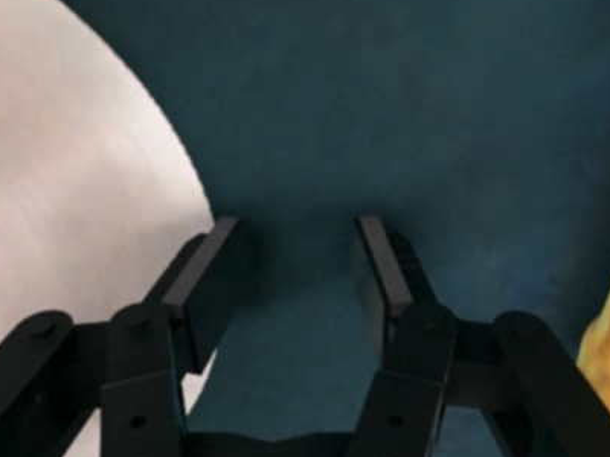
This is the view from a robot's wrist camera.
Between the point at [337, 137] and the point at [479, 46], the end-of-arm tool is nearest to the point at [337, 137].
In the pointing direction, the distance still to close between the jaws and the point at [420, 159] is 9 mm.
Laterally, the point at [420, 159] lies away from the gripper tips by 32 mm right.
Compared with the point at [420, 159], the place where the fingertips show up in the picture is lower.
